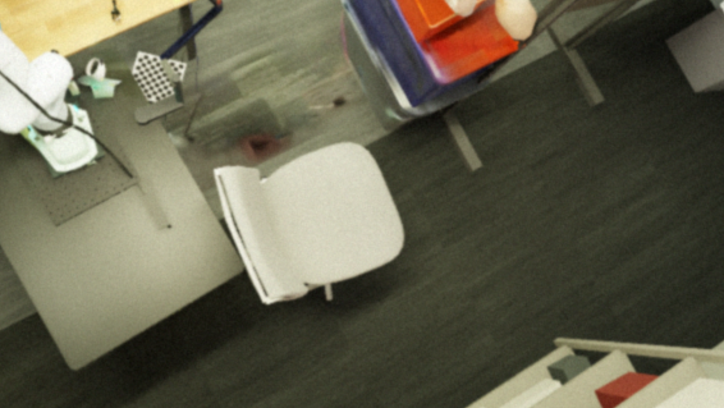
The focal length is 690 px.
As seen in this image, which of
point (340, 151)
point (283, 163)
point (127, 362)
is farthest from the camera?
point (283, 163)

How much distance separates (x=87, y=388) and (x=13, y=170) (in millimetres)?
1107

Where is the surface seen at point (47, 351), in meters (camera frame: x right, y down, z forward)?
(-1.293, 0.604, 2.869)

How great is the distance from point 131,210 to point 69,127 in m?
0.326

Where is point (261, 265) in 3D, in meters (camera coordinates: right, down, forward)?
(-0.298, 0.181, 2.056)

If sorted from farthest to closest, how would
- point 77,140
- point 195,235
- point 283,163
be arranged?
point 283,163
point 195,235
point 77,140

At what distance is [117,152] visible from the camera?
2246 millimetres

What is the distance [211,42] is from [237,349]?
1.406 metres

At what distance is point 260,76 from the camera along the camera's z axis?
322.4cm

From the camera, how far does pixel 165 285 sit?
2.228m

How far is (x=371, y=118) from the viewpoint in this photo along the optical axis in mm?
3302

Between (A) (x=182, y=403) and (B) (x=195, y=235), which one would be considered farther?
(A) (x=182, y=403)

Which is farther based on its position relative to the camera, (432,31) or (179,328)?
(179,328)

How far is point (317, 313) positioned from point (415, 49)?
4.235 feet

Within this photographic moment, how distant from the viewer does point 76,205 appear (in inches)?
86.49

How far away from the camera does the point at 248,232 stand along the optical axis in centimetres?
206.1

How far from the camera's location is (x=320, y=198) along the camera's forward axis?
263.3 centimetres

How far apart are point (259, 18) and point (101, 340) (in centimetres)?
174.0

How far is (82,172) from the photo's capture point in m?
2.215

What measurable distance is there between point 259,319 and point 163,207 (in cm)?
95.6

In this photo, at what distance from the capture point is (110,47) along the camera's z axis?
230.3 centimetres

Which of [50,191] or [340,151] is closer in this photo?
[50,191]

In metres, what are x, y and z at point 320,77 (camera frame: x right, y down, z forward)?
(-0.200, -0.606, 3.282)
